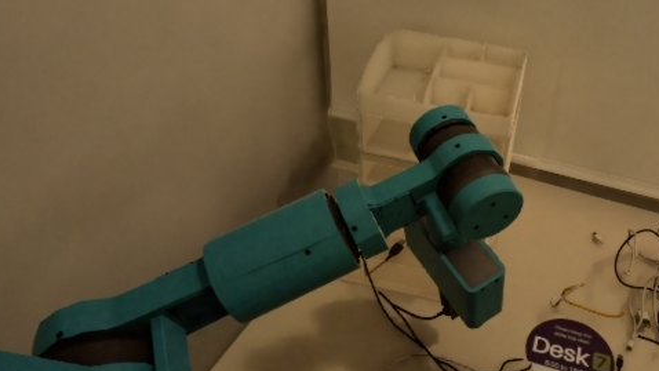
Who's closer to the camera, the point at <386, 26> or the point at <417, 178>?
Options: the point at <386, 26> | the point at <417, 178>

the point at <417, 178>

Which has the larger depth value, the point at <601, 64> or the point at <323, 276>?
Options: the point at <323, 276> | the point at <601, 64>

the point at <601, 64>

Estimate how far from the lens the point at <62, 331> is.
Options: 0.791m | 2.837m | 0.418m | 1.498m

0.418m

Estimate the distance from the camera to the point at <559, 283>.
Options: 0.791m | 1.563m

0.791m

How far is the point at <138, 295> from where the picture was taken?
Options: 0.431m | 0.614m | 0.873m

0.431m

